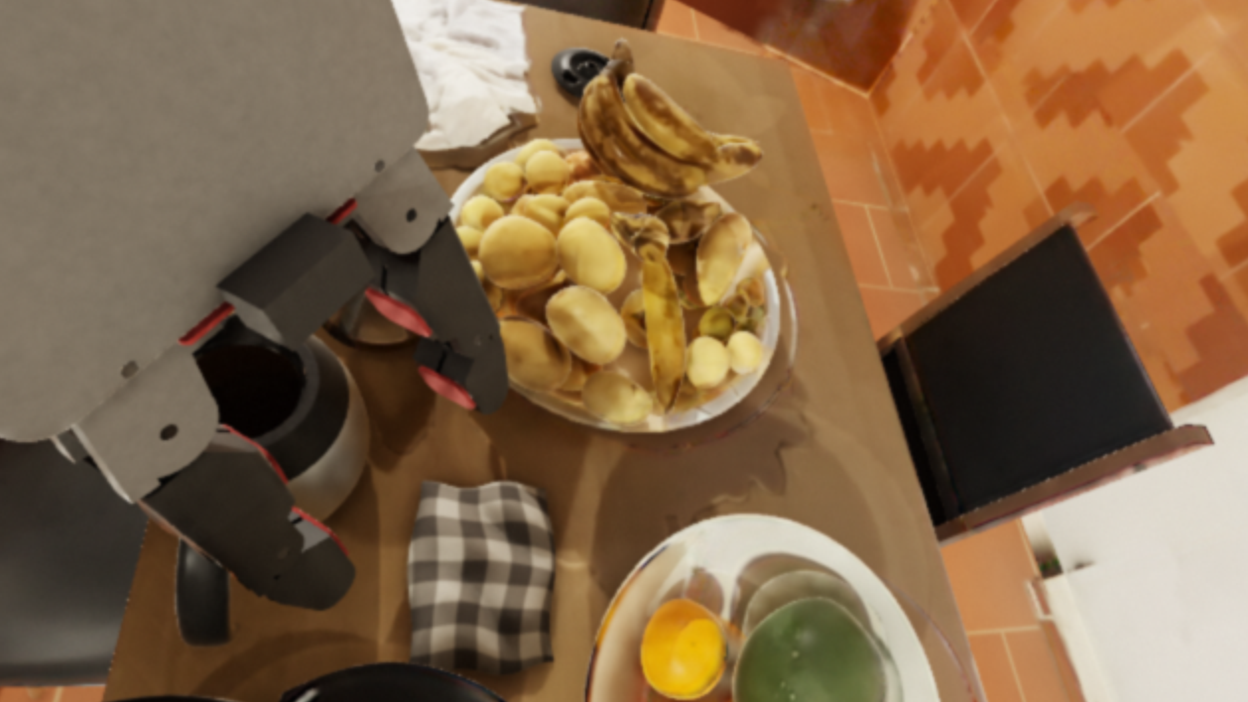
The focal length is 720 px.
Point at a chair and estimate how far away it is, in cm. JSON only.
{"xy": [1006, 395], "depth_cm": 89.9}
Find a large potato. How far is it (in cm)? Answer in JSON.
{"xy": [514, 246], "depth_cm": 55.2}
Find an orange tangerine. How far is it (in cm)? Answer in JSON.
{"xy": [697, 641], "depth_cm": 48.7}
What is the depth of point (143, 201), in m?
0.21
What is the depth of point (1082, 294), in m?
0.83
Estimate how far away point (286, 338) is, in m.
0.24
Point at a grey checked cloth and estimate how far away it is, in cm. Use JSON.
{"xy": [500, 550], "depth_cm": 51.0}
